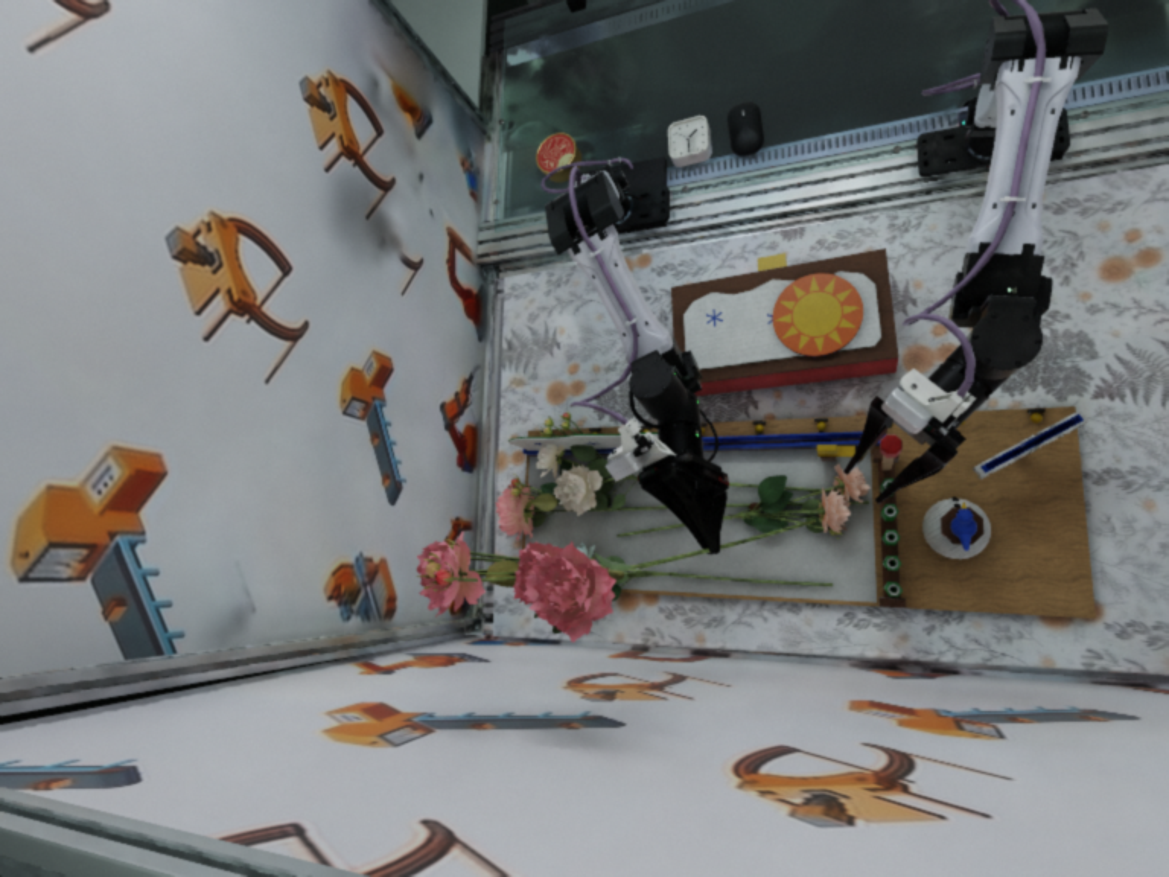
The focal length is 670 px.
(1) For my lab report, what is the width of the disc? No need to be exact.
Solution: Probably around 5in.
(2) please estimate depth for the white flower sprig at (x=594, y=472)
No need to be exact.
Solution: 44in from the camera.
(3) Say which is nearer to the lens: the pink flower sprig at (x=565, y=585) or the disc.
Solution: It looks like the pink flower sprig is nearer.
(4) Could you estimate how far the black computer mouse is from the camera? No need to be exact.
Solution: Approximately 46in.
